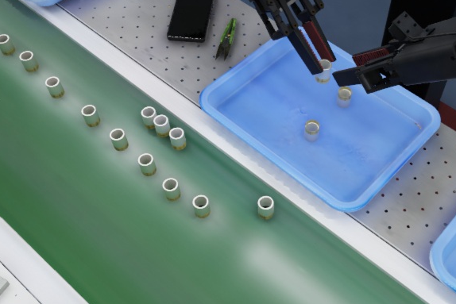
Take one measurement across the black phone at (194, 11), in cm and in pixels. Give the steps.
True size ≈ 7.4 cm
Edges: (174, 7), (211, 15)
Size in pixels = √((211 - 174)² + (15 - 7)²) = 38 px
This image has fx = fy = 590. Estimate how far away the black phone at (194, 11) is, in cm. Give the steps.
Distance = focal length · true size / size in pixels = 590 · 7.4 / 38 = 114.9 cm
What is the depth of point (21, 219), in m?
0.867
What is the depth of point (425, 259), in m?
0.837
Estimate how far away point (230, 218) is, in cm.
87.4
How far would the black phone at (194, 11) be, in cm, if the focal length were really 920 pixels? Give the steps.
Distance = focal length · true size / size in pixels = 920 · 7.4 / 38 = 179.2 cm
